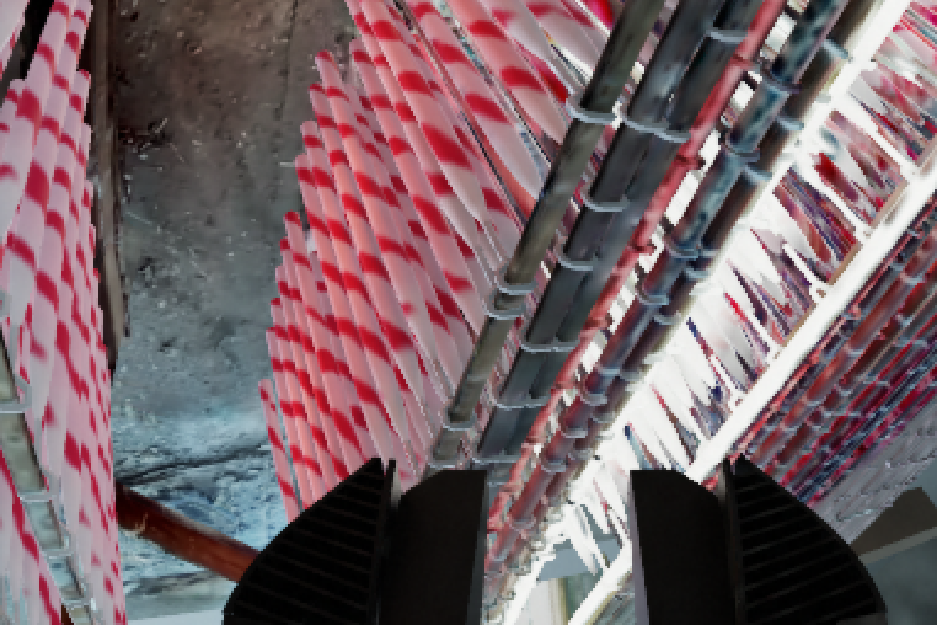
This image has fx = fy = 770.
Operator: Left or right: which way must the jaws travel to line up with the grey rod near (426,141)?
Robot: left
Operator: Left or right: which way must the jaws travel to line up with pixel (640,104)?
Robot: right
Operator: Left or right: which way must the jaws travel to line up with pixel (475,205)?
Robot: left
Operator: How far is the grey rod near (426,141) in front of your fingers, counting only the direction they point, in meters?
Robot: 0.214
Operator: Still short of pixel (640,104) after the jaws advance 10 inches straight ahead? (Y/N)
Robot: N
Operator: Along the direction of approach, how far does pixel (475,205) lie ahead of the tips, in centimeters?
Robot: 16.0
